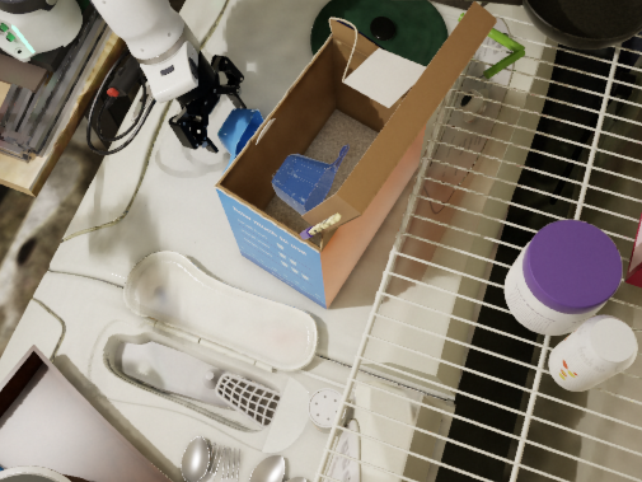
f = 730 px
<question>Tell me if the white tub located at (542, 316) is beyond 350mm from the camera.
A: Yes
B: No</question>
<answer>A: Yes</answer>
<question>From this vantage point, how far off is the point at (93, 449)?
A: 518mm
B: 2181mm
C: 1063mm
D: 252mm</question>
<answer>C: 1063mm</answer>
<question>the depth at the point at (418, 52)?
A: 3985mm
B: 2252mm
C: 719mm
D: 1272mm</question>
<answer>D: 1272mm</answer>
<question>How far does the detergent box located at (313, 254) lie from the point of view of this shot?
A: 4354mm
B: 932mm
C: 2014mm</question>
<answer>B: 932mm</answer>
